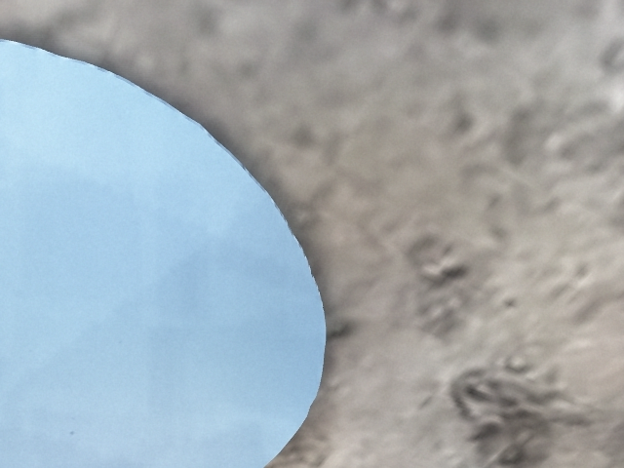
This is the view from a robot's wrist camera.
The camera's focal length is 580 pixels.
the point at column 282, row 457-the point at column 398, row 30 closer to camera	the point at column 398, row 30
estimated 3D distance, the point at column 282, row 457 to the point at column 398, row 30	96 millimetres
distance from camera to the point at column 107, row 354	111 millimetres
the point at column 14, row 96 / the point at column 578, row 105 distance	87 millimetres
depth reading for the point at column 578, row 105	94 millimetres
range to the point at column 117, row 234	98 millimetres
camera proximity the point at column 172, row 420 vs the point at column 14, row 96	the point at column 14, row 96
